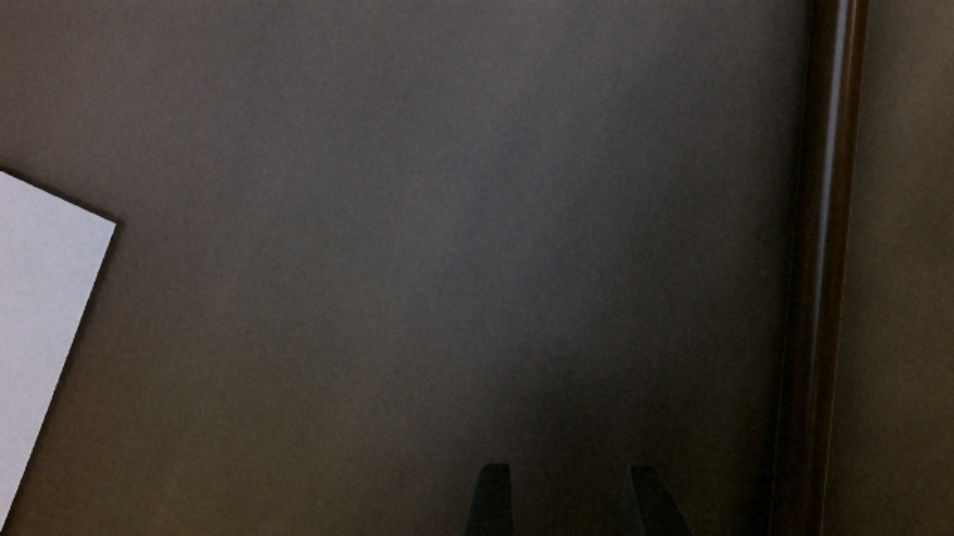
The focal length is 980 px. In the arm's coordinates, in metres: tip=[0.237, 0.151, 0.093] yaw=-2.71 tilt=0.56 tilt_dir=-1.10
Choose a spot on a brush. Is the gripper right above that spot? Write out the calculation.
Brush: pixel (801, 474)
Where the gripper would land: (550, 385)
Offset right in the picture ≈ 0.038 m
Offset up in the picture ≈ -0.011 m
Picture right, in the arm's axes = (cos(yaw), sin(yaw)) = (cos(-2.71), sin(-2.71)) = (-0.908, -0.418)
Picture up, in the arm's axes = (-sin(yaw), cos(yaw)) = (0.418, -0.908)
Move = offset right × picture right + offset up × picture up = 0.038 × (-0.908, -0.418) + (-0.011) × (0.418, -0.908) = (-0.039, -0.006) m
New position = tip + move = (0.237, 0.151) + (-0.039, -0.006) = (0.198, 0.145) m
Distance to move = √((-0.039)² + (-0.006)²) = 0.039 m
Lined up (within 0.02 m)? 0.039 ≥ 0.02, so no
